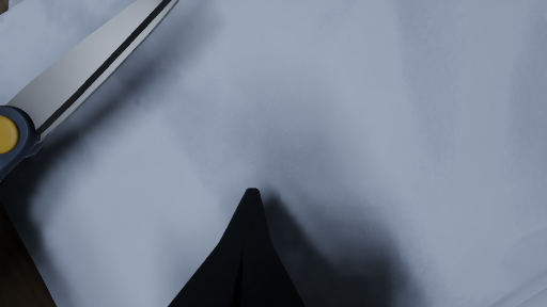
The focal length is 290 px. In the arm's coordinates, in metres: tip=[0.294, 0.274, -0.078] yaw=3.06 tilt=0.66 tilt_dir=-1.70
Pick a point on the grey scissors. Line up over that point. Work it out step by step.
Grey scissors: at (94, 59)
Going straight down, the gripper lands at: (254, 187)
Offset right in the image ≈ -0.059 m
Offset up in the image ≈ 0.054 m
Image right, in the arm's axes = (cos(yaw), sin(yaw)) = (cos(3.06), sin(3.06)) = (-0.997, 0.082)
Image up, in the arm's axes = (-sin(yaw), cos(yaw)) = (-0.082, -0.997)
Move = offset right × image right + offset up × image up = -0.059 × (-0.997, 0.082) + 0.054 × (-0.082, -0.997) = (0.054, -0.059) m
Target = tip + move = (0.294, 0.274) + (0.054, -0.059) = (0.348, 0.215) m
Distance to move = √(0.054² + (-0.059)²) = 0.080 m
Already lined up (within 0.02 m)? 0.080 ≥ 0.02, so no
